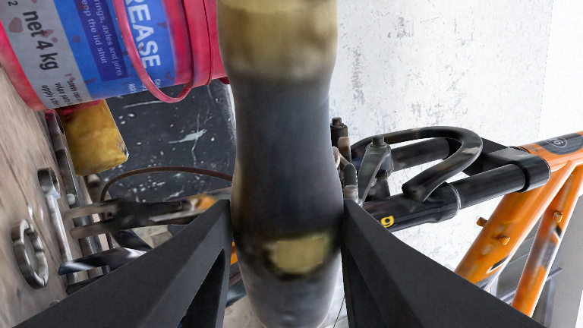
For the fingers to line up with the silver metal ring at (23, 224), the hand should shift 154mm to the left.
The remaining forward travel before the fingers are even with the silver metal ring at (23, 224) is 90mm.
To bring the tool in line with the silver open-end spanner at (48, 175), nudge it left.
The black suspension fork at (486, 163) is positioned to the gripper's right.
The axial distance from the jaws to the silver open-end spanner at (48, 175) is 177mm.
